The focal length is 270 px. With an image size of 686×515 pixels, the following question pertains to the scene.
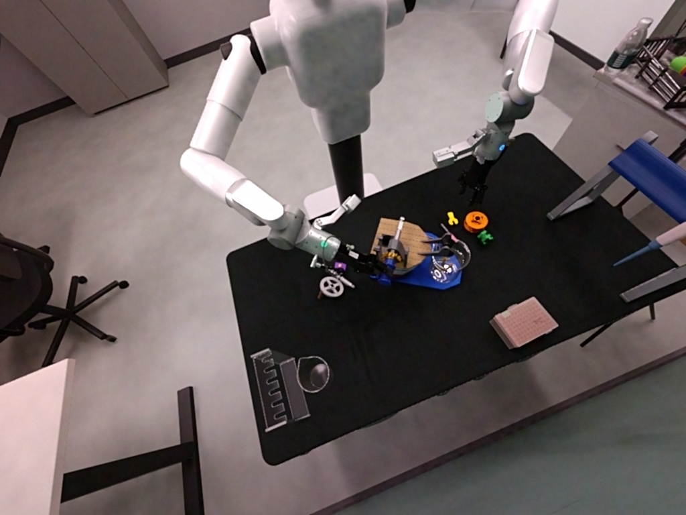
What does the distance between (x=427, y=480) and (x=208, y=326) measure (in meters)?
1.369

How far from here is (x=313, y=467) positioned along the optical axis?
1257 millimetres

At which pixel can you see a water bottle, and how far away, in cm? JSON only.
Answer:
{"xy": [621, 52], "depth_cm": 110.8}

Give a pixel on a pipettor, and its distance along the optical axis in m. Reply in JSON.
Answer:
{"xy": [678, 235], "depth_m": 0.550}

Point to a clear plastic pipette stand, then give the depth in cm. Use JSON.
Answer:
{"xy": [285, 361], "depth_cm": 73.5}

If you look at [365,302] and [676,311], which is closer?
[365,302]

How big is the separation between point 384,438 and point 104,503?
4.619ft

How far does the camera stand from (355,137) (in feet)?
3.125

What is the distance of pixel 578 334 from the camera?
68.0cm

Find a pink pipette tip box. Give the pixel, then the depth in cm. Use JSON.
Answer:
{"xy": [522, 328], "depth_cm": 65.5}

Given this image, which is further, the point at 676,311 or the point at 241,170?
the point at 241,170

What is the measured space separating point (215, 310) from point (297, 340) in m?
1.134

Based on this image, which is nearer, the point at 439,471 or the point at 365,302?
the point at 365,302

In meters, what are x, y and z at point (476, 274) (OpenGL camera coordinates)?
(0.389, -0.050, -0.784)

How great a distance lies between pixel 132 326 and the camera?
1727mm

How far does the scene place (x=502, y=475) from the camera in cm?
81.9

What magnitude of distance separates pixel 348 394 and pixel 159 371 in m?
1.427

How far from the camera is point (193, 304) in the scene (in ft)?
5.682

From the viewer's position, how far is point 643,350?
1.267 metres

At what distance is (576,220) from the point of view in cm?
81.2

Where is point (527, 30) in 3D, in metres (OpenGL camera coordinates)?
(0.412, 0.506, -0.601)
